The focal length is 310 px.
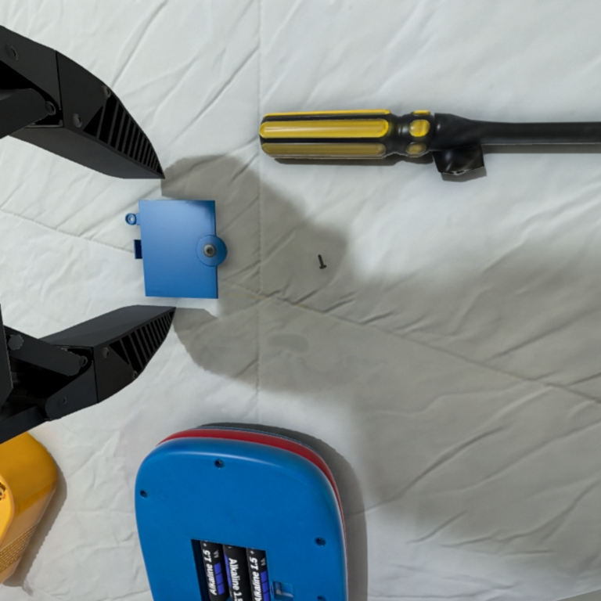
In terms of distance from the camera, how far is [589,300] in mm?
137

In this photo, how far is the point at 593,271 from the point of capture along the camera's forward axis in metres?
0.134

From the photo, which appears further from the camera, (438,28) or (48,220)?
(48,220)

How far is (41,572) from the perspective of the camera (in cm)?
27.1

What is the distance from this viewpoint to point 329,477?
0.163 meters

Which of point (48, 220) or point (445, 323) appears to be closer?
point (445, 323)

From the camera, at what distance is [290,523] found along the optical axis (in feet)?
0.526

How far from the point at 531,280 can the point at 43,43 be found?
29.9cm

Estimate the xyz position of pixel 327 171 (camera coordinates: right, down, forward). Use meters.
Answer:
(0.014, -0.065, 0.154)

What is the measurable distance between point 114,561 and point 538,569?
0.297 m

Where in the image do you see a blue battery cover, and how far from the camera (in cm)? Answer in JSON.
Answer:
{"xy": [181, 237], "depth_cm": 17.6}

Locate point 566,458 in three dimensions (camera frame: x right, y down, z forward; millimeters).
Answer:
(133, 79, 153)

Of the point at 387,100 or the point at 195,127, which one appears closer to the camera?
the point at 387,100

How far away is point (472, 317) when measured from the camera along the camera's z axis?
0.149 meters

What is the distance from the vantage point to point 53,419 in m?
0.095

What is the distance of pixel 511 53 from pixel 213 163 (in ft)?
0.474

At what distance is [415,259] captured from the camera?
0.151 metres

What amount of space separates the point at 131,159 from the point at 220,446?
0.473 feet
